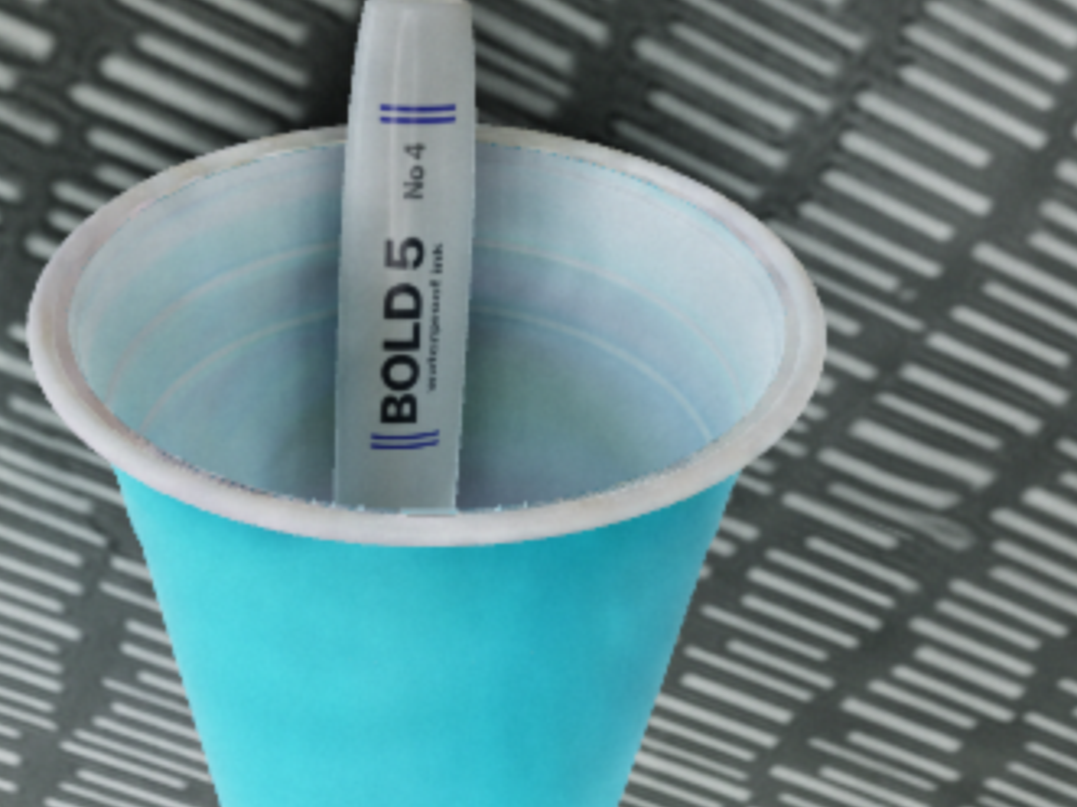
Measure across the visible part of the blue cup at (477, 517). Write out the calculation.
Real size ~ 8.6 cm
Endpoints: (172, 643), (819, 378)
Size in pixels = sqrt((819 - 172)**2 + (643 - 378)**2) = 699 px
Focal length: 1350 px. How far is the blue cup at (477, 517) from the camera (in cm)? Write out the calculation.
Distance from the camera = focal length * real size / size in pixels = 1350 * 8.6 / 699 = 16.6 cm
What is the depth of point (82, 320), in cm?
16.9
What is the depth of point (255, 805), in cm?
19.2
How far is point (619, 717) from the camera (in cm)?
18.1
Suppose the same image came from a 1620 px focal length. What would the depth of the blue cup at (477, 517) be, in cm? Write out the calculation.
Distance from the camera = focal length * real size / size in pixels = 1620 * 8.6 / 699 = 19.9 cm
